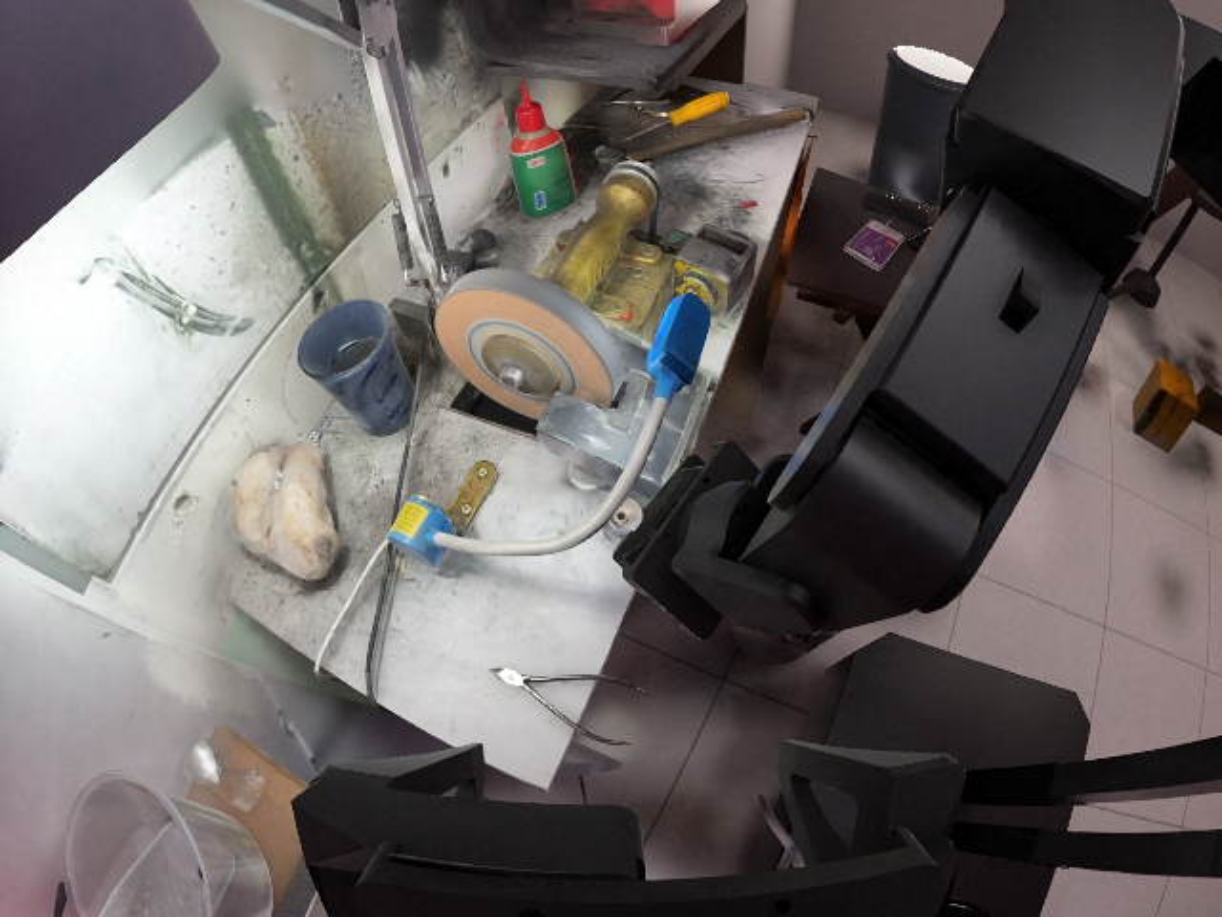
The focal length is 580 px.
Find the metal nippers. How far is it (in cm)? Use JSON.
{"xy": [514, 675], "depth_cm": 37.1}
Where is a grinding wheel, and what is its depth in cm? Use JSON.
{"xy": [516, 352], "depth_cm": 39.7}
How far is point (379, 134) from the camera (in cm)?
43.5
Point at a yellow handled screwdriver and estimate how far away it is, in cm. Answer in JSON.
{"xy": [713, 102], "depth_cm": 70.7}
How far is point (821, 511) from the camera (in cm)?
18.2
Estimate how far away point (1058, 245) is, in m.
0.164
